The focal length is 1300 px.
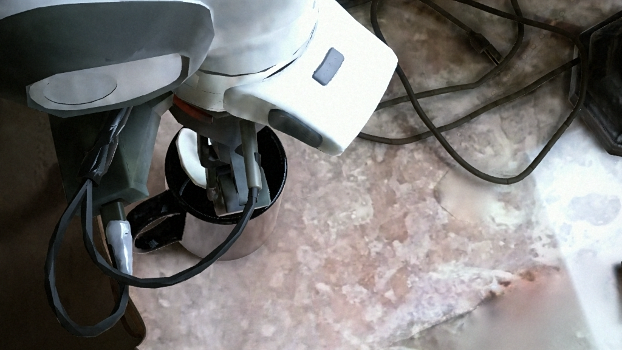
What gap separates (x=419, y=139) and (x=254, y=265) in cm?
16.2

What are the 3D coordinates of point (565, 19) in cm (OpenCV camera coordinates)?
(20.7, -12.6, 105.2)

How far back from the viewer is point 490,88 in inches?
40.33

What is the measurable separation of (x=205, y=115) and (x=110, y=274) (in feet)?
0.375

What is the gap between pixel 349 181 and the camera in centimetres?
98.6

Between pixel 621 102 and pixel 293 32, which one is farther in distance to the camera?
pixel 621 102

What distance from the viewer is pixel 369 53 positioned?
673 millimetres

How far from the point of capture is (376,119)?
1.006m

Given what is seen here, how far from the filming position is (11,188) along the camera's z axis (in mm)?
1537

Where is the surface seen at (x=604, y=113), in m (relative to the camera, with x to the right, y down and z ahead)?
(0.227, -0.047, 1.005)

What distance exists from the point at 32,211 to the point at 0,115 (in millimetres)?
129

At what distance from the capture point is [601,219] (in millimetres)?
995

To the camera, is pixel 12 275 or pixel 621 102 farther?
pixel 12 275

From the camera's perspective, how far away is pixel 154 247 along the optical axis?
3.069ft

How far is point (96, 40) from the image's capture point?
544 mm

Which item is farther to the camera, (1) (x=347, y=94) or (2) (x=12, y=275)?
(2) (x=12, y=275)

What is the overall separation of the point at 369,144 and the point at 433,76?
0.259 ft
